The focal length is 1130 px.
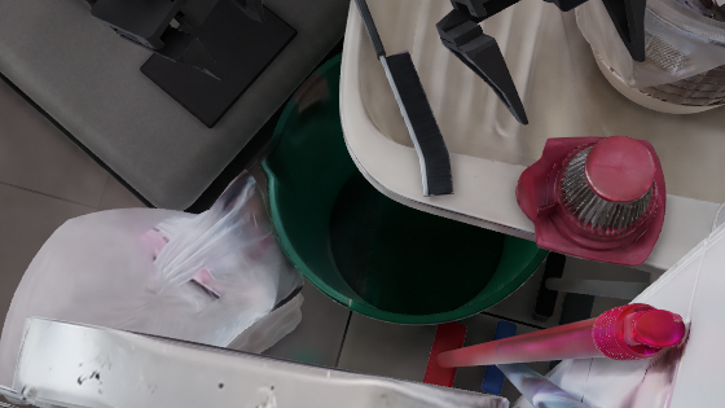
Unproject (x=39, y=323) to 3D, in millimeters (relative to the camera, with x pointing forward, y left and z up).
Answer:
(641, 185, -68)

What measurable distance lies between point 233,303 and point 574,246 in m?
0.631

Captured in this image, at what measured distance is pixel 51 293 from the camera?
1.435 m

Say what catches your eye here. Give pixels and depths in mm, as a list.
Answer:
- red broom handle (572, 340): 671 mm
- red vacuum filter (584, 188): 812 mm

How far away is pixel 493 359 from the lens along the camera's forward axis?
1.052 metres

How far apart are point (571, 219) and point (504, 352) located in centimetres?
16.5

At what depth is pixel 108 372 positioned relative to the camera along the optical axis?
61.4 cm

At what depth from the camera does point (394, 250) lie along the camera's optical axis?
1802mm

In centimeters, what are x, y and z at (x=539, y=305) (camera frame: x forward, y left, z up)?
(170.3, -26.3, -15.0)

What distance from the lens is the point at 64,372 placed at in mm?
620

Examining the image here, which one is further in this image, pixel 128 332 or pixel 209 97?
pixel 209 97

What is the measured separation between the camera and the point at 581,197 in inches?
32.37

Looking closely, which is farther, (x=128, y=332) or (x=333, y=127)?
(x=333, y=127)

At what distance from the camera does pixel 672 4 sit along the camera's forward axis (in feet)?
2.728

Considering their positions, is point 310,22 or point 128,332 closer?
point 128,332

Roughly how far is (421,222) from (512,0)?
105.0 cm

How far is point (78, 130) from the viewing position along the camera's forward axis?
1695mm

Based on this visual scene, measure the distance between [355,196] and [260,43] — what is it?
302 mm
